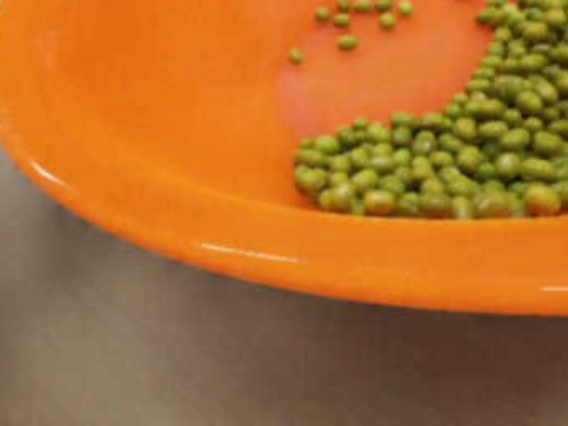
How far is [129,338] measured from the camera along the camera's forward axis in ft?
0.33

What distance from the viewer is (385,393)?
0.08 meters

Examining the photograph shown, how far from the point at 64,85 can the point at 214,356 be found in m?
0.06

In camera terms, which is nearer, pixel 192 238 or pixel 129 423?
pixel 192 238

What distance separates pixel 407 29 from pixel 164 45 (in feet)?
0.21

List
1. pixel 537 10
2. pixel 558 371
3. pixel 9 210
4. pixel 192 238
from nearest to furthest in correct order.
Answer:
1. pixel 192 238
2. pixel 558 371
3. pixel 537 10
4. pixel 9 210

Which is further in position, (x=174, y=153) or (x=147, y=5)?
(x=147, y=5)

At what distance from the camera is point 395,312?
9.3 cm

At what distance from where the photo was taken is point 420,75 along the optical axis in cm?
11.5

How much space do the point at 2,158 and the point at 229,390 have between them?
12.4 cm

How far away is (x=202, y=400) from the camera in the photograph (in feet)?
0.29

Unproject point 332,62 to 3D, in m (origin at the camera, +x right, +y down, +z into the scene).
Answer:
(0.013, -0.041, 0.126)

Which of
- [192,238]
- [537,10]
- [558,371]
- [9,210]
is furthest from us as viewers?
[9,210]

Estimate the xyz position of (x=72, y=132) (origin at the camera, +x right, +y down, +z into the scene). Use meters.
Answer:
(-0.029, -0.011, 0.060)

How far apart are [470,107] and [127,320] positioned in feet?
0.29

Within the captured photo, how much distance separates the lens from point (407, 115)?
9.7cm

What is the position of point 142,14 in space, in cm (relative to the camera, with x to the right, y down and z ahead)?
(-3.8, -5.3, 11.8)

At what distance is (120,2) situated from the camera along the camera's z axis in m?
0.11

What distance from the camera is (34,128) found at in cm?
5.8

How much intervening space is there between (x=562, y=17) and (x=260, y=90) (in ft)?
0.23

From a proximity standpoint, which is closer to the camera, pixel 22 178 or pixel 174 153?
pixel 174 153

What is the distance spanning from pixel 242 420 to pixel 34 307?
0.208ft

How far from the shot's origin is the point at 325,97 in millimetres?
118
